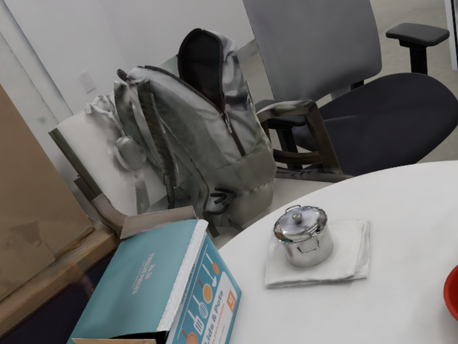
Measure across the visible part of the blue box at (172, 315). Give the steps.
Real span ≈ 22.2 cm
Opposite edges: (99, 280), (229, 342)
Span in the image = √((229 − 99)² + (342 − 280)²) = 144 px
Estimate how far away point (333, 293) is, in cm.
88.0
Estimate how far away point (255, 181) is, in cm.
139.8
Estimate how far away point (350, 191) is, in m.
1.078
